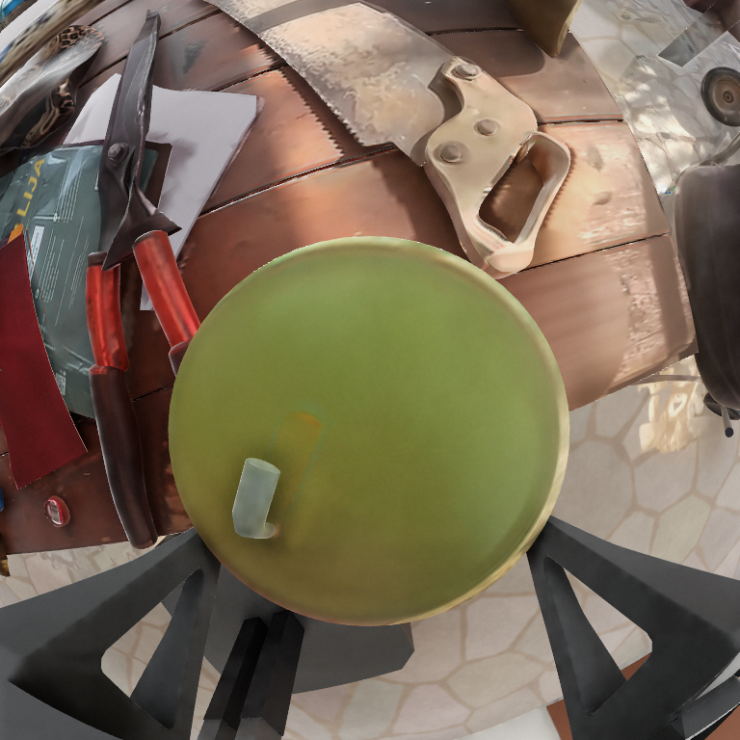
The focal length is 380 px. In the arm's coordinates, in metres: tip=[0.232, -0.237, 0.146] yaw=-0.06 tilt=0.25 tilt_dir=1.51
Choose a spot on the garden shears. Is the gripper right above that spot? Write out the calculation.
Garden shears: at (155, 262)
Going straight down, the gripper lands at: (369, 439)
Gap right in the image ≈ -0.122 m
Gap up in the image ≈ 0.110 m
Image right, in the arm's axes = (cos(yaw), sin(yaw)) = (cos(-0.06), sin(-0.06)) = (0.998, -0.060)
Image up, in the arm's axes = (-sin(yaw), cos(yaw)) = (0.060, 0.998)
Move = gap right × image right + gap up × image up = -0.122 × (0.998, -0.060) + 0.110 × (0.060, 0.998) = (-0.115, 0.117) m
New position = tip + move = (0.232, -0.237) + (-0.115, 0.117) = (0.117, -0.120) m
Length of the move = √((-0.115)² + 0.117²) = 0.164 m
Lined up (within 0.02 m)? 0.164 ≥ 0.02, so no
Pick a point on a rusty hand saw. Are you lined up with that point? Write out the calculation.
Rusty hand saw: at (478, 121)
Going straight down, the gripper lands at: (369, 439)
Gap right in the image ≈ 0.077 m
Gap up in the image ≈ 0.201 m
Image right, in the arm's axes = (cos(yaw), sin(yaw)) = (cos(-0.06), sin(-0.06)) = (0.998, -0.060)
Image up, in the arm's axes = (-sin(yaw), cos(yaw)) = (0.060, 0.998)
Move = gap right × image right + gap up × image up = 0.077 × (0.998, -0.060) + 0.201 × (0.060, 0.998) = (0.089, 0.196) m
New position = tip + move = (0.232, -0.237) + (0.089, 0.196) = (0.321, -0.041) m
Length of the move = √(0.089² + 0.196²) = 0.215 m
Lined up (within 0.02 m)? 0.215 ≥ 0.02, so no
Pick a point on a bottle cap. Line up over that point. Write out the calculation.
Bottle cap: at (60, 517)
Going straight down, the gripper lands at: (369, 439)
Gap right in the image ≈ -0.293 m
Gap up in the image ≈ -0.089 m
Image right, in the arm's axes = (cos(yaw), sin(yaw)) = (cos(-0.06), sin(-0.06)) = (0.998, -0.060)
Image up, in the arm's axes = (-sin(yaw), cos(yaw)) = (0.060, 0.998)
Move = gap right × image right + gap up × image up = -0.293 × (0.998, -0.060) + (-0.089) × (0.060, 0.998) = (-0.298, -0.071) m
New position = tip + move = (0.232, -0.237) + (-0.298, -0.071) = (-0.066, -0.308) m
Length of the move = √((-0.298)² + (-0.071)²) = 0.306 m
Lined up already (within 0.02 m)? 0.306 ≥ 0.02, so no
